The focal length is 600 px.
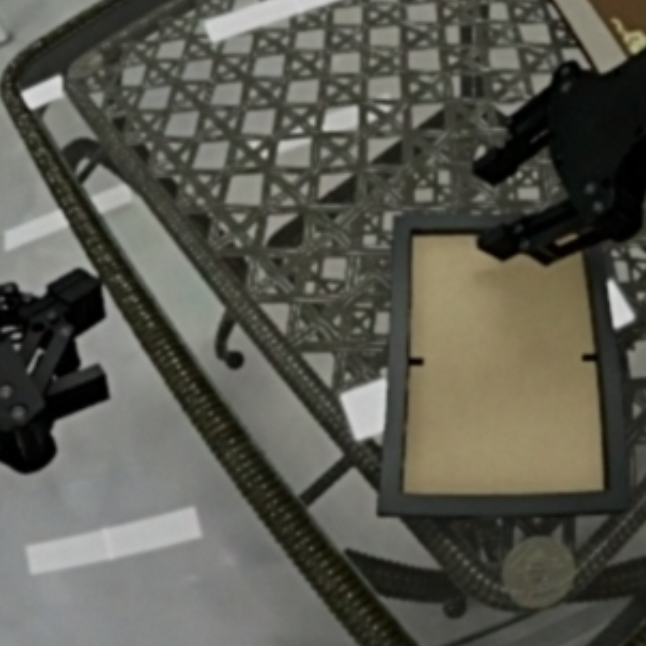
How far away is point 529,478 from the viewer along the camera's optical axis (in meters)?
0.253

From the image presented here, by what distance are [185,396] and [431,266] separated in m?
0.142

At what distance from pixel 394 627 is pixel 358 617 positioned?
0.055 ft

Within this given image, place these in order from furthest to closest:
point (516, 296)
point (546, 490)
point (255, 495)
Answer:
point (516, 296) → point (255, 495) → point (546, 490)

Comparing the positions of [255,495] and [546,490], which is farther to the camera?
[255,495]

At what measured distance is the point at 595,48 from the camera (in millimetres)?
346

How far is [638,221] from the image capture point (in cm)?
22.5

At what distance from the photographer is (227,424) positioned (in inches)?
11.33

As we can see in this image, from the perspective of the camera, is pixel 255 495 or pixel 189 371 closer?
pixel 255 495

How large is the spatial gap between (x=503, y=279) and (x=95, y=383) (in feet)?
0.663

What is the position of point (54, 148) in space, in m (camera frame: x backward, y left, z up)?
(-0.403, 0.201, 0.126)

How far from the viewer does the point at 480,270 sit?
0.982ft

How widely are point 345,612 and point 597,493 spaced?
0.390ft

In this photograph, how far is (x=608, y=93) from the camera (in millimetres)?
225

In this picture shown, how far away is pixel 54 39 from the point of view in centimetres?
46.7

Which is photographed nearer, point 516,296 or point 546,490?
point 546,490

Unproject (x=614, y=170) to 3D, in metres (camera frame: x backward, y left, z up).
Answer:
(-0.215, -0.118, 0.057)

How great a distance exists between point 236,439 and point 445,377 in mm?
103

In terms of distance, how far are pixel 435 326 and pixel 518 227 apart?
63 millimetres

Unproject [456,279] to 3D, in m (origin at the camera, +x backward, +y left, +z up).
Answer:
(-0.300, -0.068, 0.021)

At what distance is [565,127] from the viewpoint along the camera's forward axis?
9.60 inches

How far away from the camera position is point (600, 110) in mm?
228

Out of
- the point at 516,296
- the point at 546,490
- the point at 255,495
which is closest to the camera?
the point at 546,490
